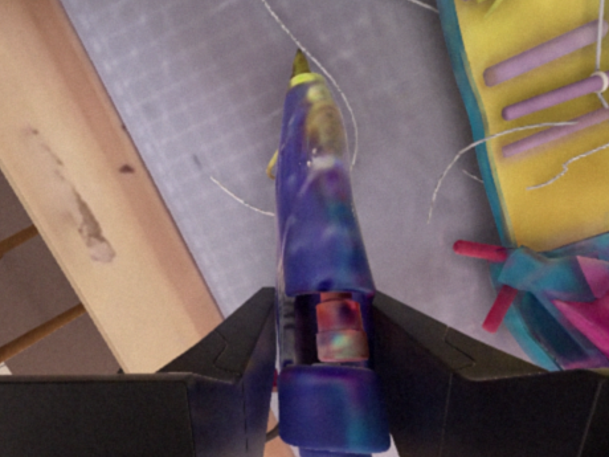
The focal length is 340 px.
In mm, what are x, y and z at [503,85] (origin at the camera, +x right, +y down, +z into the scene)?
(76, -55, 141)

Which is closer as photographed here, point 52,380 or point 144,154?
point 52,380

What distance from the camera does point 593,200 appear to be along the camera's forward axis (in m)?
0.156

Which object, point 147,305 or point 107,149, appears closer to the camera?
point 107,149

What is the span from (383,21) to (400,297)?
0.130 m

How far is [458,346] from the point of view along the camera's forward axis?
0.217 feet

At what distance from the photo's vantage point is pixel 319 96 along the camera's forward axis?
4.06 inches

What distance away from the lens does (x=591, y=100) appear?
14.5 centimetres

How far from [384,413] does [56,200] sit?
17.5 centimetres

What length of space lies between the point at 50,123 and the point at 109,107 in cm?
3.0

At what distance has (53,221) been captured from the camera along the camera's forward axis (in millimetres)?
161

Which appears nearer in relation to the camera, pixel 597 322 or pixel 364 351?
pixel 364 351

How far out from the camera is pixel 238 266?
0.565ft

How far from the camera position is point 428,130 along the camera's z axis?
164 millimetres

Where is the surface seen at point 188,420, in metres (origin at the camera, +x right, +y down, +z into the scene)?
(-0.012, 0.019, 0.033)

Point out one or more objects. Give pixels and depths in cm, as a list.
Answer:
- blue hot glue gun (318,180): 8.7 cm
- purple stick (531,103): 13.6 cm

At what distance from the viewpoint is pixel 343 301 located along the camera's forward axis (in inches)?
3.27

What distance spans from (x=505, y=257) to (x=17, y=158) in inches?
9.25
